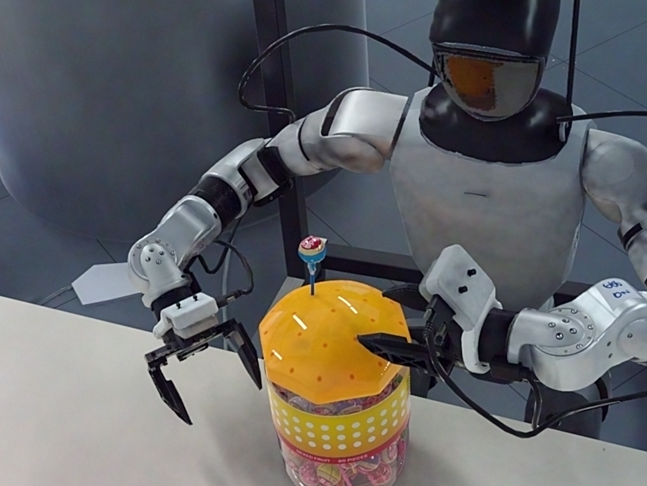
Relative to the camera, the blue lollipop @ (313,249) sits at a depth of 0.993 m.
From the lens, pixel (433,19) is about 0.966 m away.
Between the blue lollipop @ (313,249) and pixel (433,19), the distance is 0.239 m.
Pixel (217,173) is at a depth of 1.247 m.
For pixel (606,316) versus pixel (341,456), the deeper object is pixel (341,456).
From where the picture was taken, pixel (522,204) is about 1.083 m away.
Along the camera's viewing axis, pixel (195,311) is 1.097 m out.
